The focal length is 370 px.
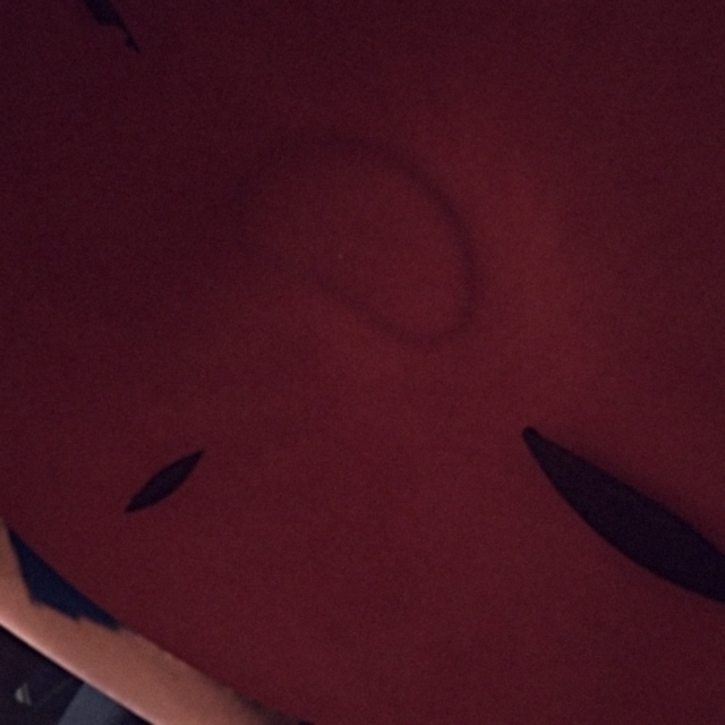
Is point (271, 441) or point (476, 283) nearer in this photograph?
point (271, 441)

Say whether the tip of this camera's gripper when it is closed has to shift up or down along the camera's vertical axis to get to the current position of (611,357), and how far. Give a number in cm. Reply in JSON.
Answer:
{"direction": "up", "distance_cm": 2.4}

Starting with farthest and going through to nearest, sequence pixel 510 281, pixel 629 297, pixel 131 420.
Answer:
1. pixel 510 281
2. pixel 131 420
3. pixel 629 297

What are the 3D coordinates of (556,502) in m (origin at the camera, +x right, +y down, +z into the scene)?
(0.040, 0.029, 0.075)

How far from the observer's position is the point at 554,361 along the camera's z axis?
87 millimetres

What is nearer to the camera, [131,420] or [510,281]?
[131,420]

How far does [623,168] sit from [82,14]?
10.4 cm

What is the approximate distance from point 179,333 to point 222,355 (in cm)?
1.4

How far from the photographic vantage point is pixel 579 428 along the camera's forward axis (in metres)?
0.076

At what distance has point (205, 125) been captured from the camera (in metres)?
0.104

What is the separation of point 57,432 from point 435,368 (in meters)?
0.097

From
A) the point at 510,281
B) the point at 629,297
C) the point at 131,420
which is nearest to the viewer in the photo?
the point at 629,297

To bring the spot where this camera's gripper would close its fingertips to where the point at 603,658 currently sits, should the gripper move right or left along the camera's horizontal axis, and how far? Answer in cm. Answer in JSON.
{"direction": "right", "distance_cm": 3.0}

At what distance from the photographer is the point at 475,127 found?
9.3 centimetres

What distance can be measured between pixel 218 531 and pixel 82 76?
3.85 inches

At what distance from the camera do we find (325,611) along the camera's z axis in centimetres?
6.5

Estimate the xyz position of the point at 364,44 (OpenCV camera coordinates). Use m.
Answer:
(0.000, -0.081, 0.093)

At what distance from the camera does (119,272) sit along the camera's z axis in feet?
0.327

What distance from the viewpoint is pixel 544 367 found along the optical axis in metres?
0.092

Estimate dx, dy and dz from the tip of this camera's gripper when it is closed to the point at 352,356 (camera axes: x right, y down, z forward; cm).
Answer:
(-0.5, -2.5, 1.7)

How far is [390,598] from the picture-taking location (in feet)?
0.232

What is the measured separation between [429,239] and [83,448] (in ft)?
0.348

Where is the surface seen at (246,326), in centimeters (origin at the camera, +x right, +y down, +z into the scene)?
(-3.6, -1.1, 11.2)

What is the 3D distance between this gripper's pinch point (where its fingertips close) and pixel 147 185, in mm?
96

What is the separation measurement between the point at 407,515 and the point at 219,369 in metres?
0.065

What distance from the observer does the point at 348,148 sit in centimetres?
11.4

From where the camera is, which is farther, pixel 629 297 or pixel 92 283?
pixel 92 283
